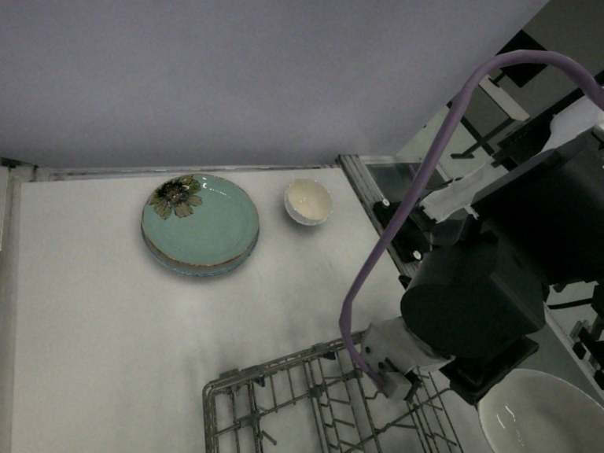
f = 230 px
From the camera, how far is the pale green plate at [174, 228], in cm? It's roughly 41.1 cm from the lens.
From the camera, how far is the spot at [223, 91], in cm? It's roughly 43.7 cm from the lens.
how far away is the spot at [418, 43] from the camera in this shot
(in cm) The camera is 50.6 cm from the spot at [418, 43].
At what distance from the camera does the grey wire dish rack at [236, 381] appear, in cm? Maybe 22.6 cm.
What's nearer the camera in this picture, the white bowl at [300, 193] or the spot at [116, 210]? Looks like the spot at [116, 210].
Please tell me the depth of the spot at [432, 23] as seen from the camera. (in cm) That's 47.6 cm.
